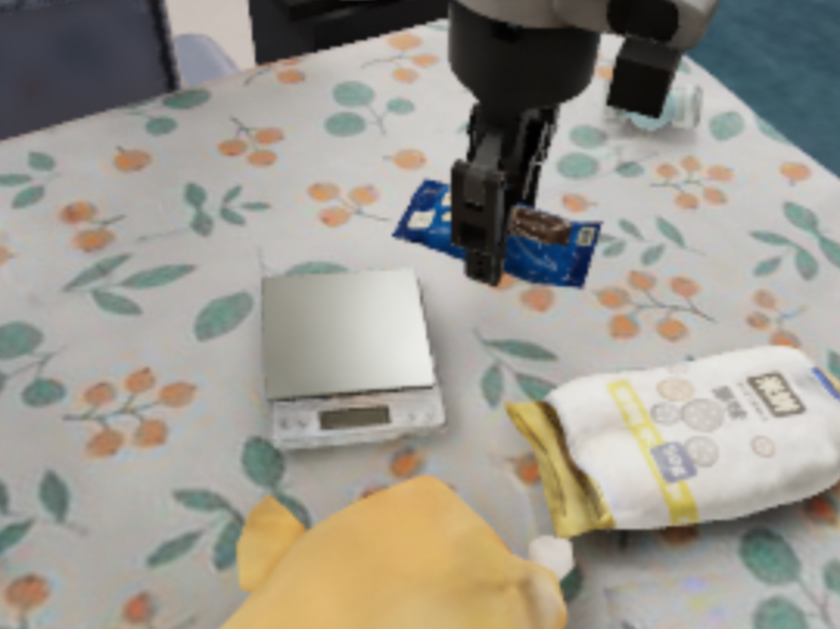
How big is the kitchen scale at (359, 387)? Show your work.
Physical span ≈ 9.8 cm
Edge pixels: (265, 364), (432, 348)
Apparent span = √((432 - 265)² + (364 - 348)²) = 168 px
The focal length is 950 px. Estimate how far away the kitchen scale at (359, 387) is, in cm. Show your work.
Distance = focal length · physical span / apparent span = 950 · 9.8 / 168 = 55.4 cm
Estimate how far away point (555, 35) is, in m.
0.43
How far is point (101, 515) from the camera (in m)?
0.50
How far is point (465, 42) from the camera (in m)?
0.45
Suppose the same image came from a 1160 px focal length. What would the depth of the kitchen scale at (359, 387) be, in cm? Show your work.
Distance = focal length · physical span / apparent span = 1160 · 9.8 / 168 = 67.7 cm
